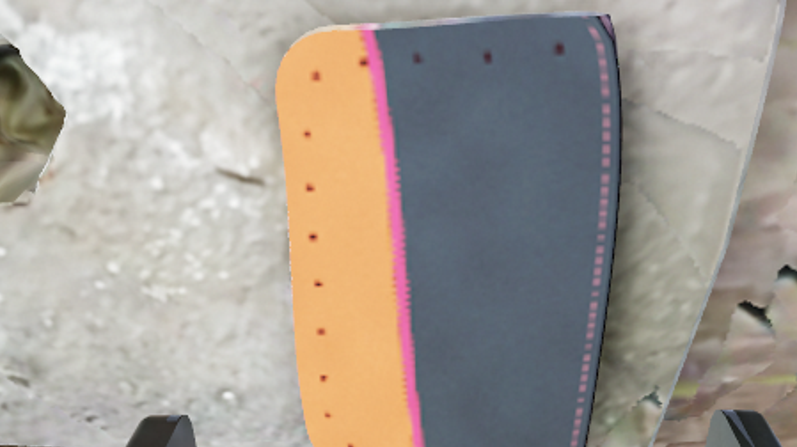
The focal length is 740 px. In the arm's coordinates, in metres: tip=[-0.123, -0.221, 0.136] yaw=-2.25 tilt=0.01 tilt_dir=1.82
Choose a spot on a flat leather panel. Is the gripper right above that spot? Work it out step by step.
Flat leather panel: at (499, 224)
Spot straight below the gripper: (451, 286)
Offset right in the image ≈ 0.011 m
Offset up in the image ≈ 0.015 m
Image right, in the arm's axes = (cos(yaw), sin(yaw)) = (cos(-2.25), sin(-2.25)) = (-0.628, -0.778)
Image up, in the arm's axes = (-sin(yaw), cos(yaw)) = (0.778, -0.628)
Move = offset right × image right + offset up × image up = 0.011 × (-0.628, -0.778) + 0.015 × (0.778, -0.628) = (0.005, -0.018) m
New position = tip + move = (-0.123, -0.221) + (0.005, -0.018) = (-0.118, -0.239) m
Distance to move = √(0.005² + (-0.018)²) = 0.019 m
Lined up (within 0.02 m)? 0.019 < 0.02, so yes
